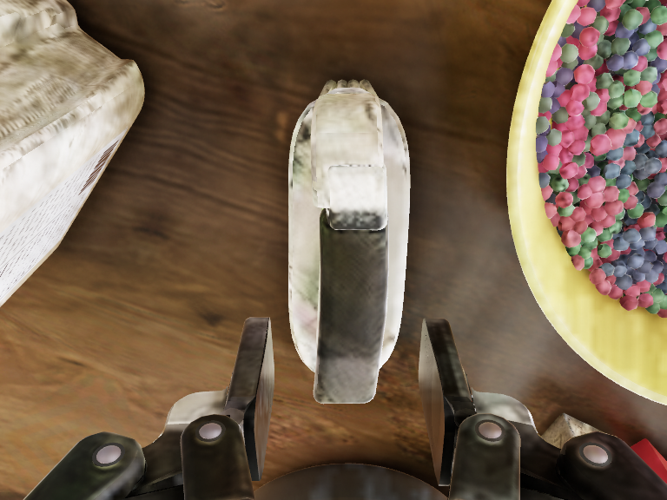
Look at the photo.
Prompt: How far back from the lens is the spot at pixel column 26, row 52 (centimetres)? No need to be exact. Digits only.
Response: 17

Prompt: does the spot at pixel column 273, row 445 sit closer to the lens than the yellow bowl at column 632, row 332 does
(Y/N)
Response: N

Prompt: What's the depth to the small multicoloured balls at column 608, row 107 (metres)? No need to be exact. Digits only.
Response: 0.19

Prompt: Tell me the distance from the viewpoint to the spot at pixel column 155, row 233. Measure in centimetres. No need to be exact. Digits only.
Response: 24

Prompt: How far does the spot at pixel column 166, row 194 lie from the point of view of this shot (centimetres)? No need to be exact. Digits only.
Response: 24

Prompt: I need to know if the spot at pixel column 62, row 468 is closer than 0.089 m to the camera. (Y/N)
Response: N

